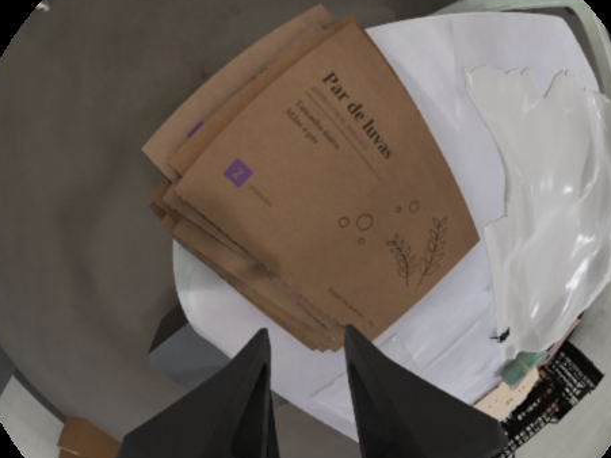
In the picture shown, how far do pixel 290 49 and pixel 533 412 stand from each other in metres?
0.96

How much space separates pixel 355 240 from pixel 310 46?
0.11 meters

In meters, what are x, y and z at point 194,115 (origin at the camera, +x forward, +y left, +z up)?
(0.112, 0.058, 0.059)

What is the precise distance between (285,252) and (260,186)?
4.0cm

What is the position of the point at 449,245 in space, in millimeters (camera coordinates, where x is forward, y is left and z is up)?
(161, -105, -12)

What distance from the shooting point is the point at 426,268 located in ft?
0.54

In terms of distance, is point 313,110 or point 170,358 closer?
point 313,110

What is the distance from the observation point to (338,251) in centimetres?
14.7

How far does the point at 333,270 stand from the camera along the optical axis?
151 millimetres

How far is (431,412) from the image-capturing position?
1.48 inches

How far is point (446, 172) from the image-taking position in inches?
5.47

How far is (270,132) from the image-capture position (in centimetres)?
11.6

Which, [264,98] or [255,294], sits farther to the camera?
[255,294]

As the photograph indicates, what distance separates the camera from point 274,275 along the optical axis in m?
0.15

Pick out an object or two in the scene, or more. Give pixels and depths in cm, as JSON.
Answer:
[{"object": "kraft envelope", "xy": [183, 206], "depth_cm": 12.5}, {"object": "black plastic crate", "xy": [520, 424], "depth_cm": 35.7}]

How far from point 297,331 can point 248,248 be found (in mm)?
87

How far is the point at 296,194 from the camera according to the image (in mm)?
130

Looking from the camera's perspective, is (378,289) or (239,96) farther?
(378,289)
